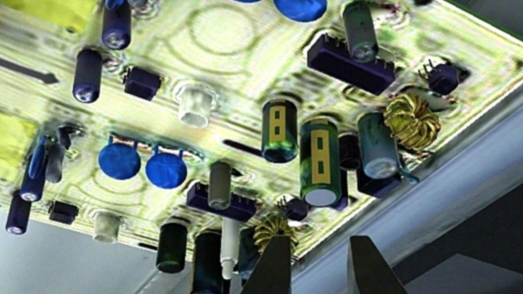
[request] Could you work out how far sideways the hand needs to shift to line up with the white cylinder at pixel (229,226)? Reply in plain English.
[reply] 24 millimetres to the left, roughly.
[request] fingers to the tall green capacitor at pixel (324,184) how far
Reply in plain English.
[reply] roughly 17 millimetres
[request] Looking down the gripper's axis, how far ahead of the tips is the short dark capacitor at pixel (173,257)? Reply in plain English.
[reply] Approx. 35 millimetres.
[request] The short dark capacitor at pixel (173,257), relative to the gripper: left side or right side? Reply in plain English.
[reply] Left for the short dark capacitor at pixel (173,257).
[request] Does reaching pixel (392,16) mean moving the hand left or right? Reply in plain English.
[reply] Should be right.
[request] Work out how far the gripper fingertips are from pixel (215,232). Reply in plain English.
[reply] The fingertips are 72 millimetres from pixel (215,232).
